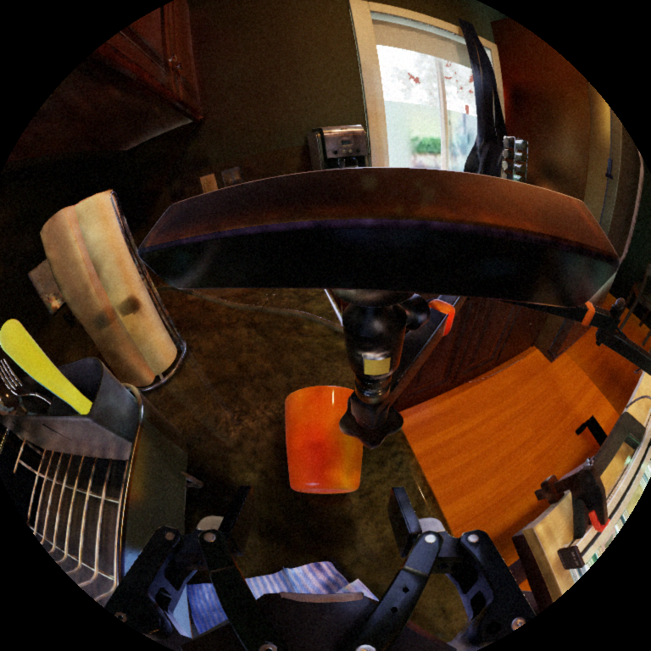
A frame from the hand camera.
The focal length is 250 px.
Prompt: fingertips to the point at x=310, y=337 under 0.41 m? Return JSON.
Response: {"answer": true}

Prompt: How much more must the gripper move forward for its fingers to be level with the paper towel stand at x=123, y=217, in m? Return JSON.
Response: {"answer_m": 0.126}

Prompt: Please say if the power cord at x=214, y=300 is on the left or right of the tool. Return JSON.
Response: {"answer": "left"}

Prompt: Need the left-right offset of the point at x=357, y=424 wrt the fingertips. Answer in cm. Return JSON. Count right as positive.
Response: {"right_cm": 2.3}

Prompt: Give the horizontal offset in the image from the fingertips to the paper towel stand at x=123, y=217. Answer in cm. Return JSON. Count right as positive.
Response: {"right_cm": -27.2}

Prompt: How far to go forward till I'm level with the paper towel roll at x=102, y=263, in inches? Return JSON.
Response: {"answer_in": 4.1}

